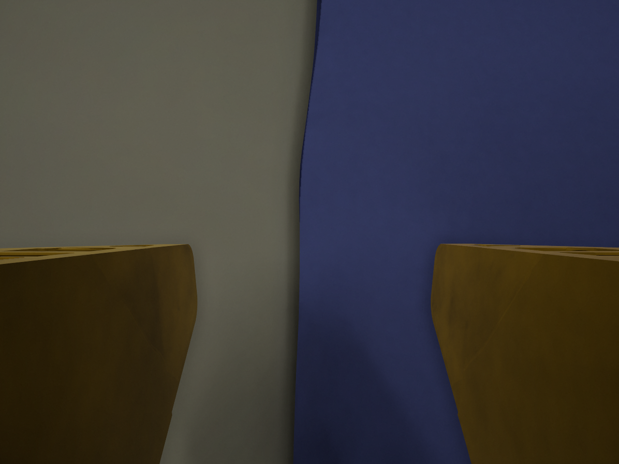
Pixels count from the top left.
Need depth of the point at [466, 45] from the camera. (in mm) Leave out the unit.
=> 137
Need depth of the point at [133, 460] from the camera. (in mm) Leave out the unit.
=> 66
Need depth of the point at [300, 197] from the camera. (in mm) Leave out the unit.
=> 128
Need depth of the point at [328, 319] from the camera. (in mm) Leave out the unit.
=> 118
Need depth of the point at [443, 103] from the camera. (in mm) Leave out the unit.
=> 132
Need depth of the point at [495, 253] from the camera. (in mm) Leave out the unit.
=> 66
